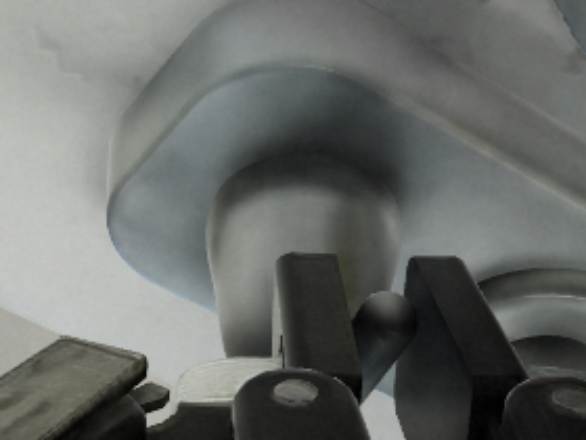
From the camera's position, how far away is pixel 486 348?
5.69 inches

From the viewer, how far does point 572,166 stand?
0.217m

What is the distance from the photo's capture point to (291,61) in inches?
7.63

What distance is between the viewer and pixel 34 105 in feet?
0.725

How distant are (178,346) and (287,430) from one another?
147 mm

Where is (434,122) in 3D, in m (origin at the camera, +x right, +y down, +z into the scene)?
(0.020, -0.014, 0.201)

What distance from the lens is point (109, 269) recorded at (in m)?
0.250

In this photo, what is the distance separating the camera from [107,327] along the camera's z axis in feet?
0.860

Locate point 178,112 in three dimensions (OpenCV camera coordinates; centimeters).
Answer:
(-1.7, -1.6, 20.2)

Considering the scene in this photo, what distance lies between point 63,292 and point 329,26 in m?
0.085

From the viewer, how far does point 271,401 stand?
126 mm

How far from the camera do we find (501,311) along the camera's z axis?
0.223 metres

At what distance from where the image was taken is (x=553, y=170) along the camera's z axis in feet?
0.699

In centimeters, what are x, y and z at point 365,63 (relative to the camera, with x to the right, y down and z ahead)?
(1.0, -2.2, 19.8)
